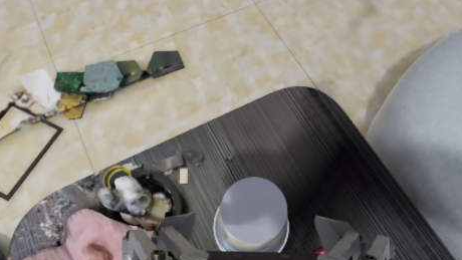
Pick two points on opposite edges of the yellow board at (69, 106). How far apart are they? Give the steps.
Real size ~ 6.2 cm
Edge pixels: (56, 105), (85, 108)
Apparent size = sqrt((85 - 56)**2 + (108 - 105)**2) = 29 px
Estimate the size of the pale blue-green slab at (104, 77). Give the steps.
Real size ~ 8.1 cm
Edge pixels: (83, 82), (121, 74)
Apparent size = sqrt((121 - 83)**2 + (82 - 74)**2) = 39 px
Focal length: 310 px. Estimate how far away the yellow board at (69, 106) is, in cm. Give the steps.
Distance from the camera = focal length * real size / apparent size = 310 * 6.2 / 29 = 66.3 cm
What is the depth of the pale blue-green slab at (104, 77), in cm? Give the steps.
Distance from the camera = focal length * real size / apparent size = 310 * 8.1 / 39 = 64.4 cm
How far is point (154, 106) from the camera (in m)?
0.680
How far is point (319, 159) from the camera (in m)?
0.363
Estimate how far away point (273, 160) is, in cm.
36.1
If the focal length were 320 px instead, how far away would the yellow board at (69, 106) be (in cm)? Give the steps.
Distance from the camera = focal length * real size / apparent size = 320 * 6.2 / 29 = 68.4 cm
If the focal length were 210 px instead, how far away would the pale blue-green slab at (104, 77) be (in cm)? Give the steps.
Distance from the camera = focal length * real size / apparent size = 210 * 8.1 / 39 = 43.6 cm
